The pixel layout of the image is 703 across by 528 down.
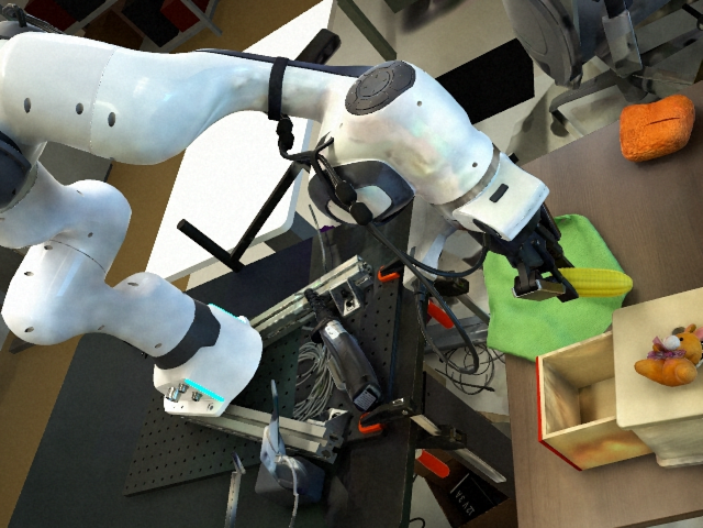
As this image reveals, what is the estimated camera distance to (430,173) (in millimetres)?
744

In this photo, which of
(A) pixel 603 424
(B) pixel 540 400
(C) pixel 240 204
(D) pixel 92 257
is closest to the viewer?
(A) pixel 603 424

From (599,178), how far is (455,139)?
541 mm

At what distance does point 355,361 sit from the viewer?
45.56 inches

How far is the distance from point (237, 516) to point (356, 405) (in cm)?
28.2

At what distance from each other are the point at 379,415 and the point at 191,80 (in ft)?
1.788

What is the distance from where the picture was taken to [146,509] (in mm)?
1388

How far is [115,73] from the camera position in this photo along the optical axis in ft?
2.445

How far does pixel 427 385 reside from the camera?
1.325 meters

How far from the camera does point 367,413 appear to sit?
1139 millimetres

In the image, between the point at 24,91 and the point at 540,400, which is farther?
the point at 540,400

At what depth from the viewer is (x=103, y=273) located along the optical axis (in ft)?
3.721

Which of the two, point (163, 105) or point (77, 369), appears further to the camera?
point (77, 369)

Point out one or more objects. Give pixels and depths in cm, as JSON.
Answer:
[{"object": "orange toy", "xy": [673, 363], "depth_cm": 79.3}, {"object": "yellow corn", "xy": [603, 279], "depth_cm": 89.2}, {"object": "orange block", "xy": [670, 121], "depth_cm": 109.9}]

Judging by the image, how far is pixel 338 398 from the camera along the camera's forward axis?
1.209m

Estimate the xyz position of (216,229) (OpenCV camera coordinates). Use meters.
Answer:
(-0.312, -0.080, 1.835)

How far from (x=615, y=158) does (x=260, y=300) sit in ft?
2.285

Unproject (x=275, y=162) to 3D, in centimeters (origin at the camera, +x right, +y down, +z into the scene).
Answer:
(-17.7, -23.5, 183.5)
